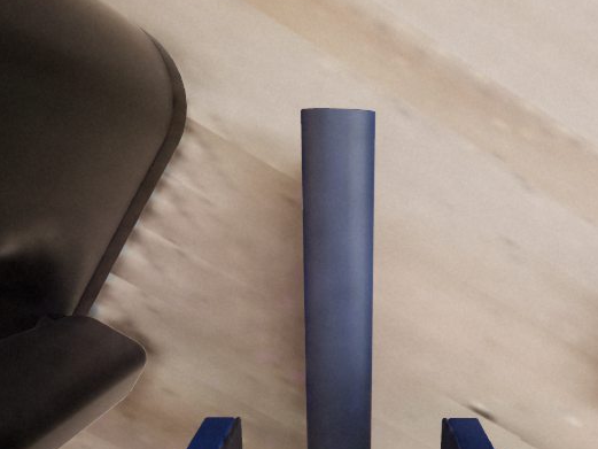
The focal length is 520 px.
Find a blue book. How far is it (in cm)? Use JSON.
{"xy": [334, 202], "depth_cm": 14.6}
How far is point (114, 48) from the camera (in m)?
0.19
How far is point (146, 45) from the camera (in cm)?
22.5
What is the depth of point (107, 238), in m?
0.25
